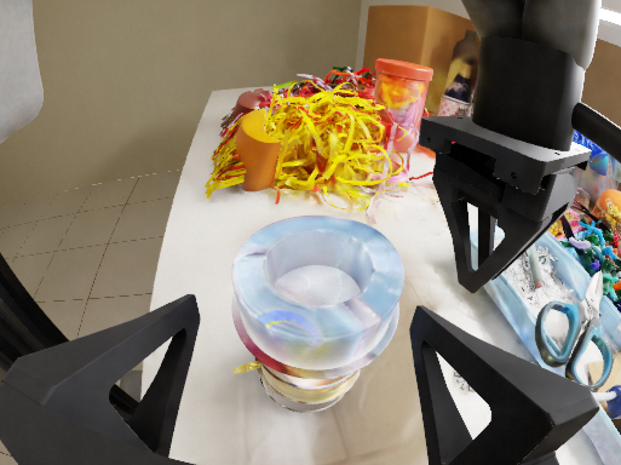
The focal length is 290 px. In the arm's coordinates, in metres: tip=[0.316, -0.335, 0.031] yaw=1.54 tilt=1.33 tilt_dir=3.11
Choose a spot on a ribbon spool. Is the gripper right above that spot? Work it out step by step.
Ribbon spool: at (305, 396)
Where the gripper would land: (303, 344)
Offset right in the picture ≈ 0.002 m
Offset up in the picture ≈ -0.011 m
Picture right, in the arm's axes = (cos(yaw), sin(yaw)) = (cos(1.54), sin(1.54)) = (0.031, 1.000)
Picture up, in the arm's axes = (-sin(yaw), cos(yaw)) = (-1.000, 0.031)
Move = offset right · picture right + offset up · picture up = 0.002 · (0.031, 1.000) + (-0.011) · (-1.000, 0.031) = (0.011, 0.002) m
Goal = tip + move = (0.316, -0.335) + (0.011, 0.002) = (0.327, -0.333) m
Distance to move = √(0.011² + 0.002²) = 0.011 m
Lined up (within 0.02 m)? 0.011 < 0.02, so yes
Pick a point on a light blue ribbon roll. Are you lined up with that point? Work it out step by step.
Light blue ribbon roll: at (318, 299)
Where the gripper would land: (303, 344)
Offset right in the picture ≈ 0.006 m
Offset up in the picture ≈ 0.027 m
Picture right, in the arm's axes = (cos(yaw), sin(yaw)) = (cos(1.54), sin(1.54)) = (0.031, 1.000)
Picture up, in the arm's axes = (-sin(yaw), cos(yaw)) = (-1.000, 0.031)
Move = offset right · picture right + offset up · picture up = 0.006 · (0.031, 1.000) + 0.027 · (-1.000, 0.031) = (-0.027, 0.007) m
Goal = tip + move = (0.316, -0.335) + (-0.027, 0.007) = (0.289, -0.328) m
Distance to move = √((-0.027)² + 0.007²) = 0.028 m
Lined up (within 0.02 m)? 0.028 ≥ 0.02, so no
